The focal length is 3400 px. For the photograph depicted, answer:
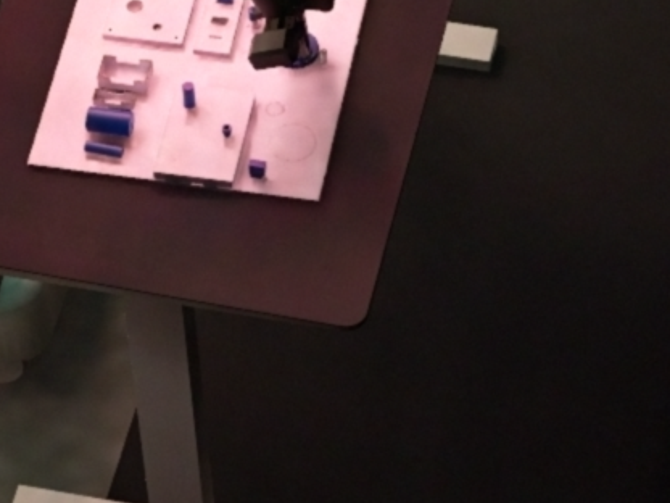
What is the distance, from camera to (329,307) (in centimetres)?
425.3

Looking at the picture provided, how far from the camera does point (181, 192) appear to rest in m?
4.370

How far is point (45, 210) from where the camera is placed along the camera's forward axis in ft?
14.303

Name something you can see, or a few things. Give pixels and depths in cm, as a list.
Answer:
- large blue cylinder [105,120]: 440.1 cm

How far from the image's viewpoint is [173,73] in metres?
4.485

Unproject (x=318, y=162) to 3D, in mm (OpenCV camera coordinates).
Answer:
(-22, -115, 4386)

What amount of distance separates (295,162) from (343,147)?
0.068 metres

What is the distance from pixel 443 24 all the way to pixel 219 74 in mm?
309

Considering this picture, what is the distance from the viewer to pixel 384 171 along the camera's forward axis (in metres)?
4.381

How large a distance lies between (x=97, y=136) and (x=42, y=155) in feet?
0.250

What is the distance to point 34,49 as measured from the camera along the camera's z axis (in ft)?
14.853

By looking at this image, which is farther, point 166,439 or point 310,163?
point 166,439

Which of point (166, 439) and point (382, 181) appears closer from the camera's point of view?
point (382, 181)

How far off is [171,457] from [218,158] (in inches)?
20.57

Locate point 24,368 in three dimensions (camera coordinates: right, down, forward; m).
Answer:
(-0.462, 0.174, 5.060)

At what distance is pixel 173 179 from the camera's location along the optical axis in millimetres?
4373

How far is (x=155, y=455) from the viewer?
4.706 meters
